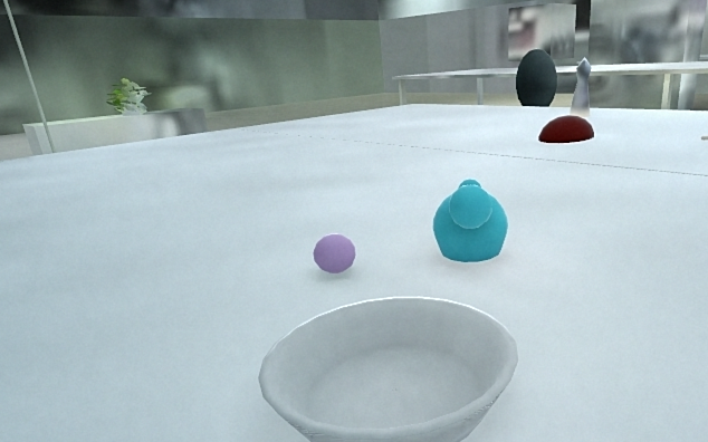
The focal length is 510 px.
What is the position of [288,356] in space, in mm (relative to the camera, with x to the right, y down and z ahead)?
(-27, 56, 214)

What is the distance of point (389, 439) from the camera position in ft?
0.50

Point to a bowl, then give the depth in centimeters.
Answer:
(403, 351), 23.2 centimeters

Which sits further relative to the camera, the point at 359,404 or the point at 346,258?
the point at 346,258

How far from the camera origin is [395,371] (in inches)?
8.53

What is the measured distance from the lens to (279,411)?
17.2 centimetres

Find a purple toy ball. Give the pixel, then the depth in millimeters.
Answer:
[335, 260], 329 millimeters

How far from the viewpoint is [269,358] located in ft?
0.68

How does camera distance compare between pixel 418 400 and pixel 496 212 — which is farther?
pixel 496 212

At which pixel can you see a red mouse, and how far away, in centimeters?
(573,126), 74.8 centimeters

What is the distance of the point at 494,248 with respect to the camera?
331 mm

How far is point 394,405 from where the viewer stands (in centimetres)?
19.4

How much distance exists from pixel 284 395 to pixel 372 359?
0.166 feet

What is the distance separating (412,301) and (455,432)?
0.09m

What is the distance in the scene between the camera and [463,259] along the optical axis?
1.096ft

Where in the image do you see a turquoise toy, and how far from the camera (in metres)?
[478,237], 0.323 metres

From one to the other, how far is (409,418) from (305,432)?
0.131 feet

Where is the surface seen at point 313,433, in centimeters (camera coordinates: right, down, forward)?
(-1.3, 6.8, 16.3)

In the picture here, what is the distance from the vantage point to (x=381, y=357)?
0.23m
